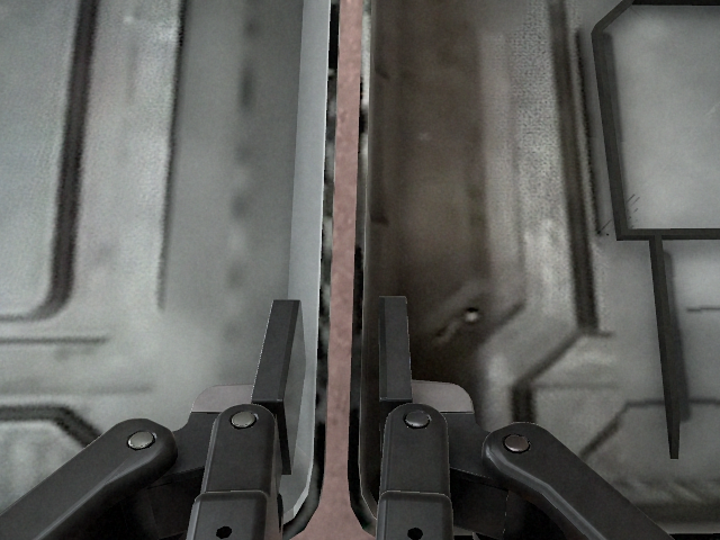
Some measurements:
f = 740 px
Not the pixel distance, the real one: how far is pixel (684,287) from pixel (234,518)? Use mm.
150 mm

pixel (446,228) vs pixel (548,503), which is further away
pixel (446,228)

What's the distance from my viewpoint to pixel (471,480)? Use mm.
135 mm

How far are pixel (446,228) and pixel (548,503) from each other? Use mm.
104 mm

Of pixel (376,311) and pixel (617,24), which sits deeper in the scene?
pixel (617,24)

Please tell me the depth of pixel (684,287) as seen from the camera. Use mm.
209 mm

